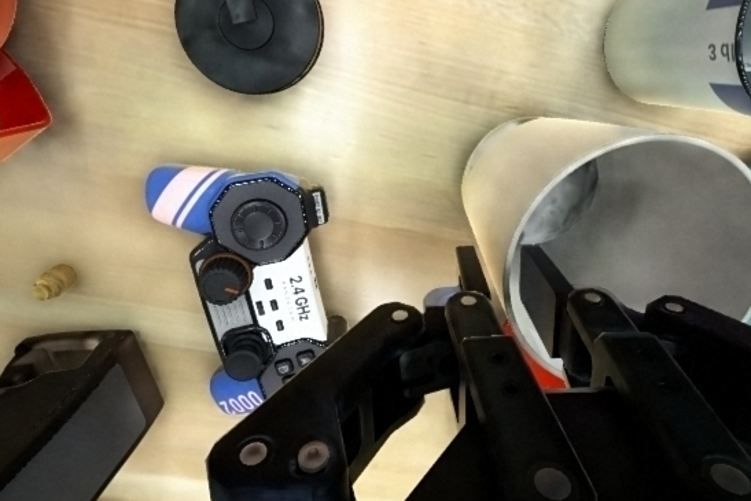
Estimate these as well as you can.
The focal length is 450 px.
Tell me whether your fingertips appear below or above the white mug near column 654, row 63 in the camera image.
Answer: below
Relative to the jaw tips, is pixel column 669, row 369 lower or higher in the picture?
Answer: lower
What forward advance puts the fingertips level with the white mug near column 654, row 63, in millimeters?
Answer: 71 millimeters
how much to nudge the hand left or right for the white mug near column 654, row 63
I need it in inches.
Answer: 3.3 inches to the right
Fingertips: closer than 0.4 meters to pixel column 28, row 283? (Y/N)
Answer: Y
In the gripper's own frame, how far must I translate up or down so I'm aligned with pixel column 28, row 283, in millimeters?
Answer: 52 millimeters down
